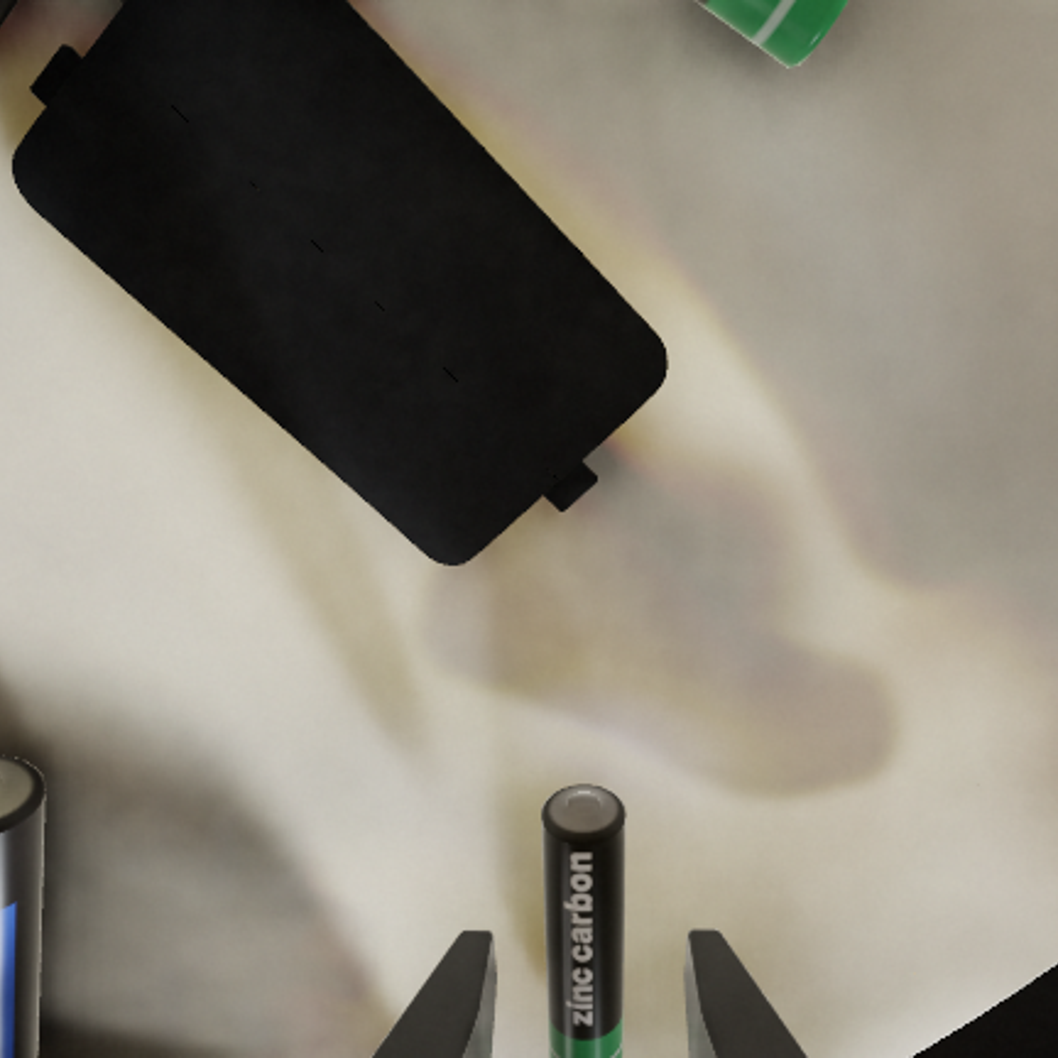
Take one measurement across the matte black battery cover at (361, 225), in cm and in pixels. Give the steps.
True size ≈ 3.5 cm
Opposite edges: (226, 379), (457, 118)
Size in pixels = sqrt((457 - 226)^2 + (379 - 118)^2) = 349 px
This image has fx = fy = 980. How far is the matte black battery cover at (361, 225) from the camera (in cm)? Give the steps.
Distance = focal length * true size / size in pixels = 980 * 3.5 / 349 = 9.8 cm
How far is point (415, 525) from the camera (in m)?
0.106
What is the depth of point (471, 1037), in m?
0.102
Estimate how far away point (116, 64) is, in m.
0.087
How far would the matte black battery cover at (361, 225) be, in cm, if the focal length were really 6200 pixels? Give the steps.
Distance = focal length * true size / size in pixels = 6200 * 3.5 / 349 = 62.2 cm
